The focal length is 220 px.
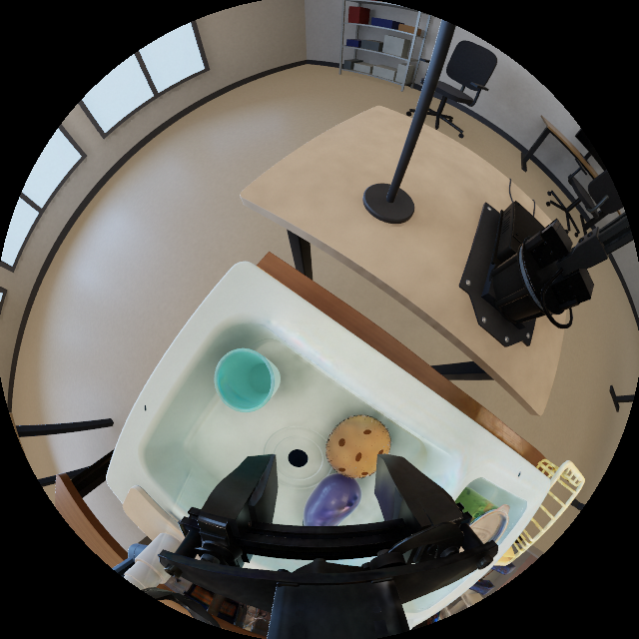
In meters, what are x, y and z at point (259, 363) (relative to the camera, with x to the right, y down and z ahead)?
(-0.052, 0.038, 0.186)

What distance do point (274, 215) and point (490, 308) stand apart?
32.3 centimetres

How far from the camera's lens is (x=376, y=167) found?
0.302 meters

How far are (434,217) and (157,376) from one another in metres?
0.379

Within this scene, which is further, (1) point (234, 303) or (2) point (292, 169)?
(2) point (292, 169)

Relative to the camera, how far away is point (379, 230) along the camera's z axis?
270 millimetres

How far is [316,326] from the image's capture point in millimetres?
137

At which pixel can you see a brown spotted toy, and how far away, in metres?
[349,436], 0.150 metres

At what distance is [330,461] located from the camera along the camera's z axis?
14.9 cm

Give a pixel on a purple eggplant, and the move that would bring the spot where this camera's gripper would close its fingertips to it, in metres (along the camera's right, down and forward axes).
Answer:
(327, 507), offset (0.003, 0.065, 0.036)

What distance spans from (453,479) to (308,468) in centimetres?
12.3

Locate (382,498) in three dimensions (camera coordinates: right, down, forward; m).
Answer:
(0.028, 0.080, 0.075)

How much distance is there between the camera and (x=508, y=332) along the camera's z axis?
0.233 metres

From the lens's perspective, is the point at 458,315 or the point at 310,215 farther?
the point at 310,215

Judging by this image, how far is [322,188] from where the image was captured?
0.288 m

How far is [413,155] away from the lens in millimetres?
315

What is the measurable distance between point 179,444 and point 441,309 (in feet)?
1.063

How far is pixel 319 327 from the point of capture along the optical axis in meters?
0.136

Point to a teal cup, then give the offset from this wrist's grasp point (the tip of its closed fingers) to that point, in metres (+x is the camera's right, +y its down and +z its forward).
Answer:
[245, 382], offset (-0.066, -0.022, 0.086)

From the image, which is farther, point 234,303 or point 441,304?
point 441,304
